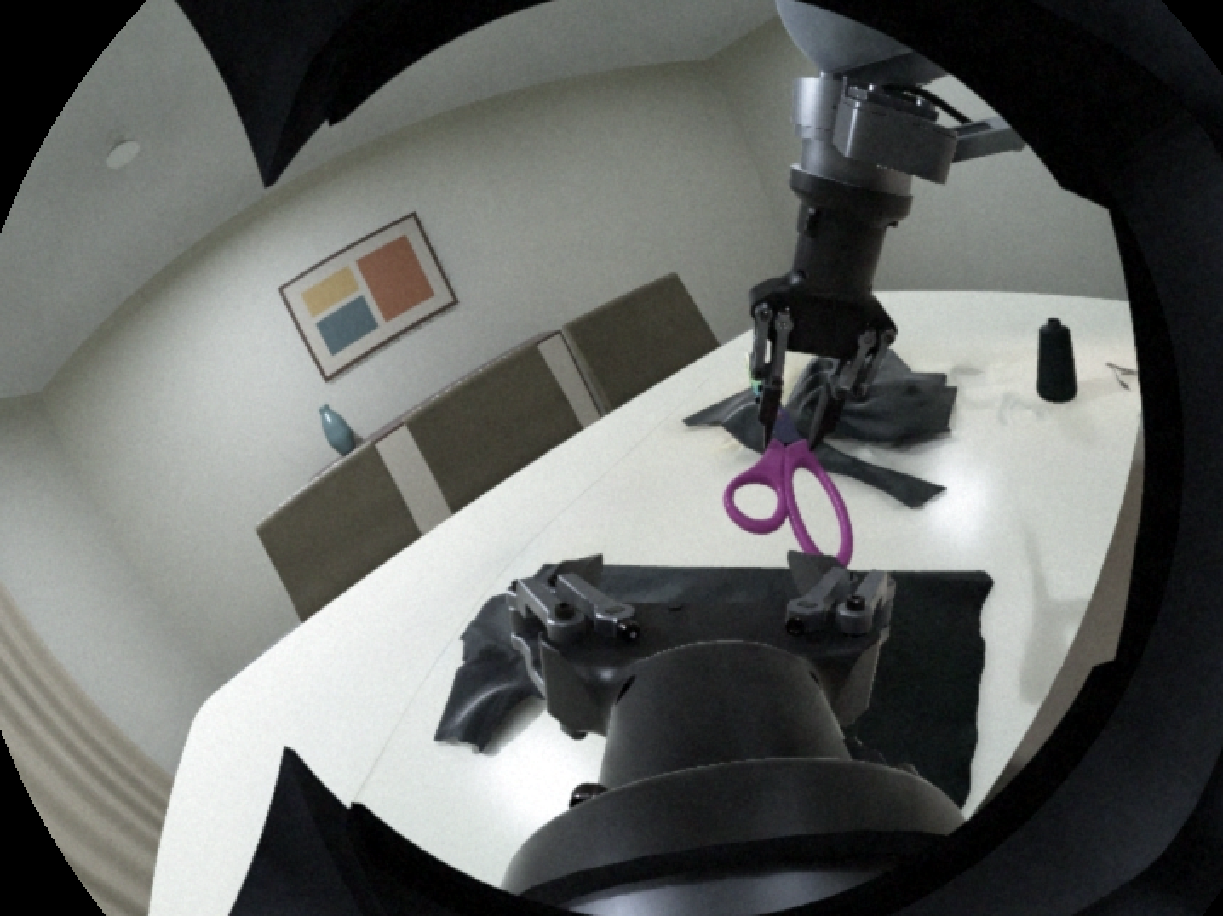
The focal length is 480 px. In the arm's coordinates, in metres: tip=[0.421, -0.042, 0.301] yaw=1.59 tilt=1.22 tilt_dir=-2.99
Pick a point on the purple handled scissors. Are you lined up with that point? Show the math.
Purple handled scissors: at (782, 472)
Going straight down, the gripper lands at: (781, 745)
Gap right in the image ~ 0.058 m
Gap up in the image ~ 0.102 m
Image right, in the arm's axes = (cos(yaw), sin(yaw)) = (cos(1.59), sin(1.59)) = (-0.019, 1.000)
Image up, in the arm's axes = (-sin(yaw), cos(yaw)) = (-1.000, -0.019)
Move = gap right * image right + gap up * image up = 0.058 * (-0.019, 1.000) + 0.102 * (-1.000, -0.019) = (-0.103, 0.056) m
Target = tip + move = (0.421, -0.042) + (-0.103, 0.056) = (0.318, 0.014) m
Distance to move = sqrt((-0.103)**2 + 0.056**2) = 0.117 m
Lined up (within 0.02 m)? 0.117 >= 0.02, so no
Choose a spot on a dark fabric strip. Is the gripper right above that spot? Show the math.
Dark fabric strip: at (910, 492)
Going straight down, the gripper lands at: (781, 745)
Gap right in the image ~ 0.210 m
Gap up in the image ~ 0.260 m
Image right, in the arm's axes = (cos(yaw), sin(yaw)) = (cos(1.59), sin(1.59)) = (-0.019, 1.000)
Image up, in the arm's axes = (-sin(yaw), cos(yaw)) = (-1.000, -0.019)
Move = gap right * image right + gap up * image up = 0.210 * (-0.019, 1.000) + 0.260 * (-1.000, -0.019) = (-0.264, 0.205) m
Target = tip + move = (0.421, -0.042) + (-0.264, 0.205) = (0.157, 0.163) m
Distance to move = sqrt((-0.264)**2 + 0.205**2) = 0.334 m
Lined up (within 0.02 m)? 0.334 >= 0.02, so no
